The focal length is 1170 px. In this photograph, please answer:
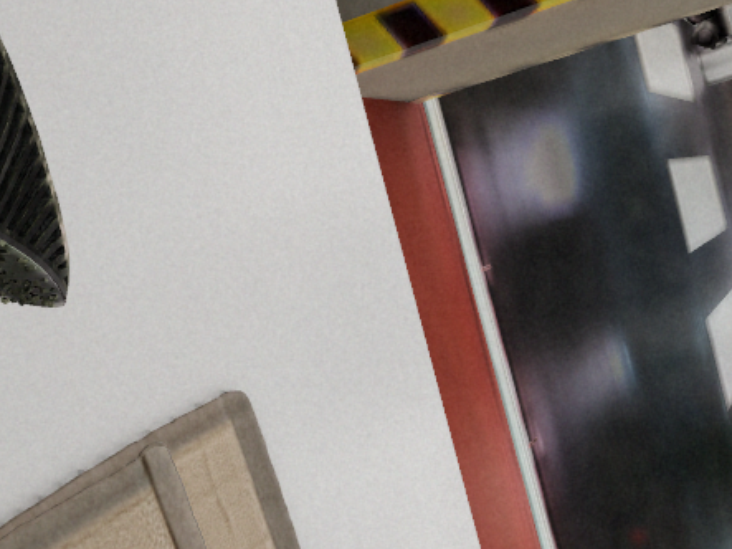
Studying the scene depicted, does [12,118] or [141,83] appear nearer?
[12,118]

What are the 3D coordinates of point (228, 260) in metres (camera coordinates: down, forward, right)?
(-0.005, 0.486, -0.056)

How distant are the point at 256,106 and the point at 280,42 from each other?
0.169 feet

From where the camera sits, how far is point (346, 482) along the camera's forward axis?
527 mm

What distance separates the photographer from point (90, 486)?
1.222ft

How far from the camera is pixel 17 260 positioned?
6.96 inches

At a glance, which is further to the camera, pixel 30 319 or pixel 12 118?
pixel 30 319

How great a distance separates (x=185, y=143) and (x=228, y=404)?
10.7 centimetres

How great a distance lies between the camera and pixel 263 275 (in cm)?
50.7

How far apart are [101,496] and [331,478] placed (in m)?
0.157

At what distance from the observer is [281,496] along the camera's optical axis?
46.7 cm

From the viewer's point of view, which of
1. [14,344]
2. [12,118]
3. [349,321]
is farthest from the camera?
[349,321]

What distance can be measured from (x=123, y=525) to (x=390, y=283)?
0.269 metres

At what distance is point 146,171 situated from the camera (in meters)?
0.450

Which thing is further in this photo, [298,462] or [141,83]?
[298,462]

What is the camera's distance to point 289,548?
18.31 inches

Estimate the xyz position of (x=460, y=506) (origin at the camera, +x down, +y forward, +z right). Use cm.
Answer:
(12.7, 63.3, 5.1)

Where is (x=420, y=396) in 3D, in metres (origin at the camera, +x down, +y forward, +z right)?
(0.065, 0.622, 0.029)

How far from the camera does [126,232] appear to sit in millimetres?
430

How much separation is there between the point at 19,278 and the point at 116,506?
0.209 metres

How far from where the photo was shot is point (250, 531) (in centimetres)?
44.5

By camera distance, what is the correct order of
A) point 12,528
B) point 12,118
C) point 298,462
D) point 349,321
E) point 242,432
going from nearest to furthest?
1. point 12,118
2. point 12,528
3. point 242,432
4. point 298,462
5. point 349,321

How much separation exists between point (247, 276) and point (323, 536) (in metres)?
0.115
